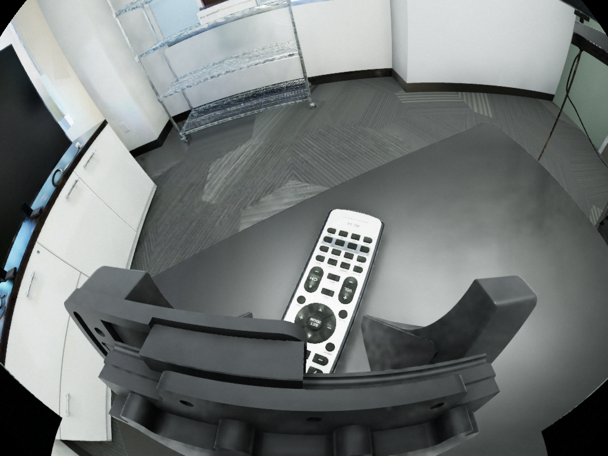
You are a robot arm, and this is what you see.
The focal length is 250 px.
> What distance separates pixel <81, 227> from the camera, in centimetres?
about 97.1 centimetres
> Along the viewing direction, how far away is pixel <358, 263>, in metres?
about 0.184 metres
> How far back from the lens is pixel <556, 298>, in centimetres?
about 13.9 centimetres
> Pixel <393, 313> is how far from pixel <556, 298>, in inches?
about 6.7 inches
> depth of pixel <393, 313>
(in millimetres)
about 177 millimetres
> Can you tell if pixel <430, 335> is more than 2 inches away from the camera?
yes
